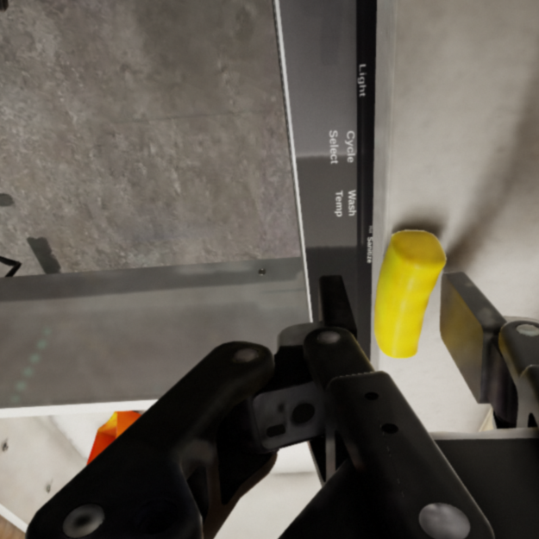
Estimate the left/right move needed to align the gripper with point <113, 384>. 14.7 cm to the left, more or less.
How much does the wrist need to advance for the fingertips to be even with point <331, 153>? About 6.3 cm.
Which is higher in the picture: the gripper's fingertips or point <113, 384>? The gripper's fingertips are higher in the picture.
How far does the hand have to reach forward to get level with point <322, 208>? It's 7.8 cm.
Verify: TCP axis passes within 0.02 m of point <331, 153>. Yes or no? No
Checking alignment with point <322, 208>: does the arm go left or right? Looks like left.
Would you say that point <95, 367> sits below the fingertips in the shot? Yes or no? Yes.
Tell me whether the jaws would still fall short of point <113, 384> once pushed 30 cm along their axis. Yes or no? No
